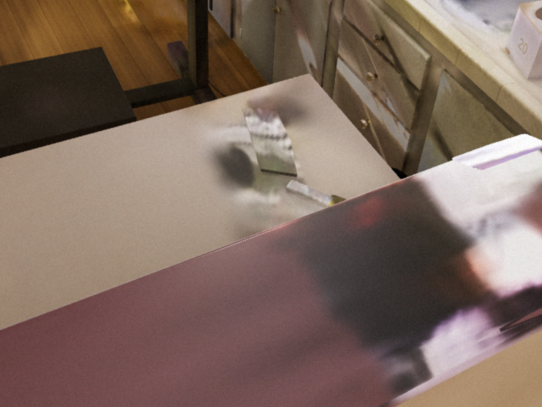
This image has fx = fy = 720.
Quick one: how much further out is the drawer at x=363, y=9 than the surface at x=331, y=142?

0.57 metres

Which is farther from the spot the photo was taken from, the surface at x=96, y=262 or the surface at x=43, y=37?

the surface at x=43, y=37

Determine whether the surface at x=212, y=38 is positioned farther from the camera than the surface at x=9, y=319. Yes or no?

yes

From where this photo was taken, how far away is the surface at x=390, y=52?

2.01 metres

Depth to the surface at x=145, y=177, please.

1.41 metres

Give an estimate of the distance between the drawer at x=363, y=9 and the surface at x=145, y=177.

0.97 metres

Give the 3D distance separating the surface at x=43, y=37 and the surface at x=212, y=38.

0.73 metres

